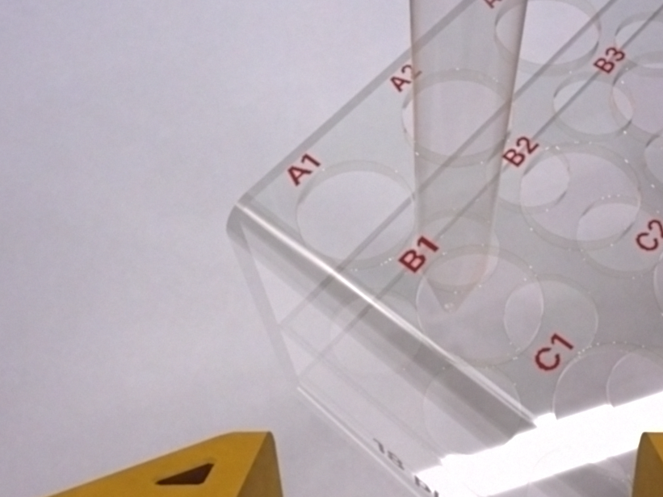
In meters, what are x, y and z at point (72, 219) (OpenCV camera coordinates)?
(-0.066, -0.007, 0.226)

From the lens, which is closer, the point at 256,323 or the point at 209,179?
the point at 256,323

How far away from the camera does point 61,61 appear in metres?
0.254

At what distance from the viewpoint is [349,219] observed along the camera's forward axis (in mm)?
217

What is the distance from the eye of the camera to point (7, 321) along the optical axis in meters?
0.213

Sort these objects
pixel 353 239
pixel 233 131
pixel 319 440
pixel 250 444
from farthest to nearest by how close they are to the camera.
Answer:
pixel 233 131 > pixel 353 239 > pixel 319 440 > pixel 250 444

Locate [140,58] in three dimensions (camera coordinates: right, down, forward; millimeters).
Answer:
(-54, -54, 252)

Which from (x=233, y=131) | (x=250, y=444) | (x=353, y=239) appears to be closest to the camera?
(x=250, y=444)

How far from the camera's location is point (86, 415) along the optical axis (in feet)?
0.652

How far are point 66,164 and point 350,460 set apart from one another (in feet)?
0.366

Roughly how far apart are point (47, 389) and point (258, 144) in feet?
0.263

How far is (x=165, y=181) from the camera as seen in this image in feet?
0.751

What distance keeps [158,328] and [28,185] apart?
2.29 inches

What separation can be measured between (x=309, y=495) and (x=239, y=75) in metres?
0.119

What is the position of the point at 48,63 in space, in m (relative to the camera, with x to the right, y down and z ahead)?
(-0.081, -0.053, 0.254)

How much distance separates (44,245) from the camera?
0.223 m

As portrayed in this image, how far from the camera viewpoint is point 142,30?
257 millimetres

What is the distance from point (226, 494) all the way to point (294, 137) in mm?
162

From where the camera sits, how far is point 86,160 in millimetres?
235

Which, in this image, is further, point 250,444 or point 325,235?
point 325,235

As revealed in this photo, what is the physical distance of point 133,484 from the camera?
8.1 centimetres
